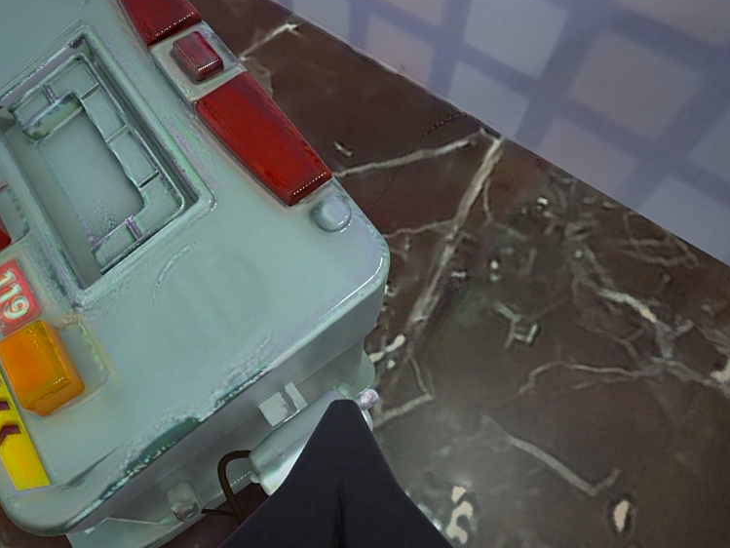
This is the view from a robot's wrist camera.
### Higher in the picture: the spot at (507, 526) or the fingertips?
The fingertips.

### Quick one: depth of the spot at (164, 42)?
Approx. 227 mm.

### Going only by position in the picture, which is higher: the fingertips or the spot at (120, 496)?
The fingertips.

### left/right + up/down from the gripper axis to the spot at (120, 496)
Left 76 mm and down 80 mm.

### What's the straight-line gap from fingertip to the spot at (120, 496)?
Approx. 120 mm.

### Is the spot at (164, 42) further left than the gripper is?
Yes.

